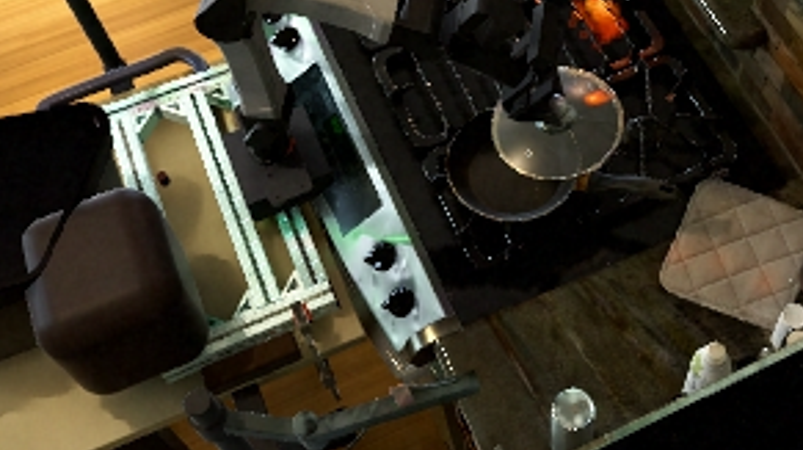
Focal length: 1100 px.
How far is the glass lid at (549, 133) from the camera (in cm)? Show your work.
Actual size ~ 18.7 cm
Endpoints: (503, 160), (614, 96)
Size in the image = sqrt((614 - 503)**2 + (160 - 96)**2) = 128 px
Distance from the camera = focal length * actual size / size in the image = 1100 * 18.7 / 128 = 160.7 cm
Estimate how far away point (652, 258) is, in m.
1.667
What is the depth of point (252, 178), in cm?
173.7
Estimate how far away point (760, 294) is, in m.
1.627
